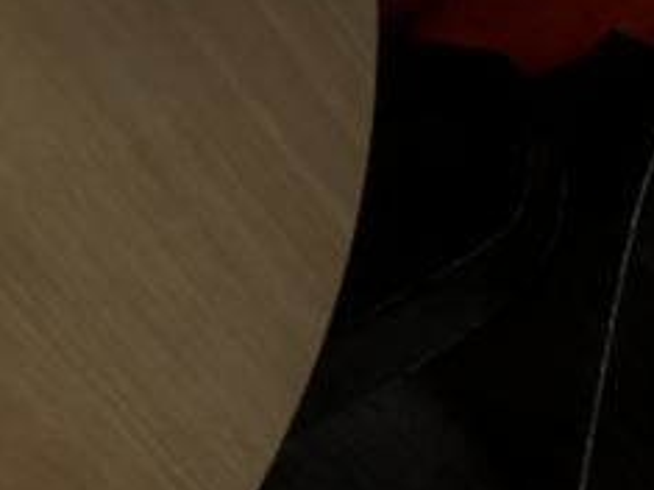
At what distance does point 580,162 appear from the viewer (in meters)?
1.51

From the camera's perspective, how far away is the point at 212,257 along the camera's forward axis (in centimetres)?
42.5

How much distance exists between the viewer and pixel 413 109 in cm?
73.9

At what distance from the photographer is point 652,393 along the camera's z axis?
5.147 feet

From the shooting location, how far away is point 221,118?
16.81 inches

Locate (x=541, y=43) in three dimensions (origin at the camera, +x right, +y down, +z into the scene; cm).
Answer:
(11.3, -11.6, 53.4)

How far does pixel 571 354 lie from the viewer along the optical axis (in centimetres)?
149.7

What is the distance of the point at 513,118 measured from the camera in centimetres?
145.5

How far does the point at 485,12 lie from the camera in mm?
546

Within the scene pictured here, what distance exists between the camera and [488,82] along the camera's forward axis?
0.65m
